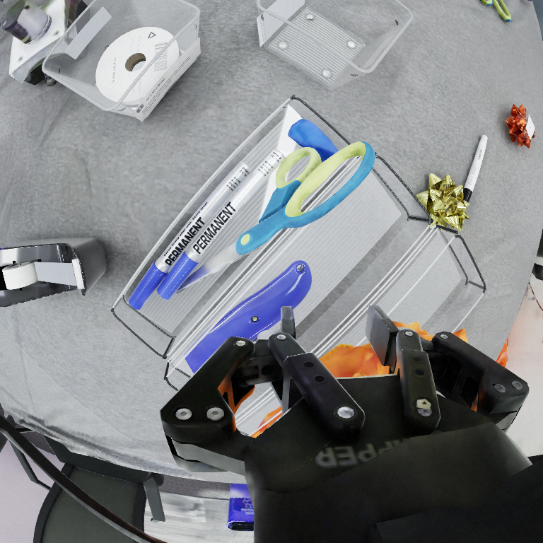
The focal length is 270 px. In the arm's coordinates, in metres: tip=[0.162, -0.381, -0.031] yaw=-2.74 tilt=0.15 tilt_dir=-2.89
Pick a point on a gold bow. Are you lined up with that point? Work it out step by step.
Gold bow: pixel (452, 212)
Where the gripper would land: (308, 287)
Offset right in the picture ≈ 0.175 m
Offset up in the picture ≈ 0.069 m
Picture right, in the arm's axes = (cos(yaw), sin(yaw)) = (cos(-2.74), sin(-2.74)) = (-0.920, -0.391)
Picture up, in the arm's axes = (-sin(yaw), cos(yaw)) = (0.391, -0.920)
Move = offset right × picture right + offset up × picture up = 0.175 × (-0.920, -0.391) + 0.069 × (0.391, -0.920) = (-0.134, -0.132) m
New position = tip + move = (0.162, -0.381) + (-0.134, -0.132) = (0.028, -0.513) m
Distance to move = √((-0.134)² + (-0.132)²) = 0.188 m
Lined up (within 0.02 m)? 0.188 ≥ 0.02, so no
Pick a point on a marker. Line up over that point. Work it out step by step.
Marker: pixel (211, 232)
Where the gripper would land: (308, 287)
Offset right in the picture ≈ -0.081 m
Offset up in the picture ≈ 0.045 m
Picture right, in the arm's axes = (cos(yaw), sin(yaw)) = (cos(-2.74), sin(-2.74)) = (-0.920, -0.391)
Picture up, in the arm's axes = (-sin(yaw), cos(yaw)) = (0.391, -0.920)
Move = offset right × picture right + offset up × picture up = -0.081 × (-0.920, -0.391) + 0.045 × (0.391, -0.920) = (0.092, -0.010) m
New position = tip + move = (0.162, -0.381) + (0.092, -0.010) = (0.254, -0.391) m
Distance to move = √(0.092² + (-0.010)²) = 0.093 m
Lined up before moving (within 0.02 m)? 0.093 ≥ 0.02, so no
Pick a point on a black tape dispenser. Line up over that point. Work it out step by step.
Black tape dispenser: pixel (45, 262)
Where the gripper would land: (308, 287)
Offset right in the picture ≈ -0.238 m
Offset up in the picture ≈ 0.033 m
Picture right, in the arm's axes = (cos(yaw), sin(yaw)) = (cos(-2.74), sin(-2.74)) = (-0.920, -0.391)
Picture up, in the arm's axes = (-sin(yaw), cos(yaw)) = (0.391, -0.920)
Move = offset right × picture right + offset up × picture up = -0.238 × (-0.920, -0.391) + 0.033 × (0.391, -0.920) = (0.232, 0.063) m
New position = tip + move = (0.162, -0.381) + (0.232, 0.063) = (0.394, -0.318) m
Distance to move = √(0.232² + 0.063²) = 0.240 m
Lined up before moving (within 0.02 m)? 0.240 ≥ 0.02, so no
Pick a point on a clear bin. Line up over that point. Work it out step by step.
Clear bin: pixel (153, 82)
Where the gripper would land: (308, 287)
Offset right in the picture ≈ -0.123 m
Offset up in the picture ≈ 0.171 m
Picture right, in the arm's axes = (cos(yaw), sin(yaw)) = (cos(-2.74), sin(-2.74)) = (-0.920, -0.391)
Picture up, in the arm's axes = (-sin(yaw), cos(yaw)) = (0.391, -0.920)
Move = offset right × picture right + offset up × picture up = -0.123 × (-0.920, -0.391) + 0.171 × (0.391, -0.920) = (0.180, -0.109) m
New position = tip + move = (0.162, -0.381) + (0.180, -0.109) = (0.342, -0.490) m
Distance to move = √(0.180² + (-0.109)²) = 0.210 m
Lined up before moving (within 0.02 m)? 0.210 ≥ 0.02, so no
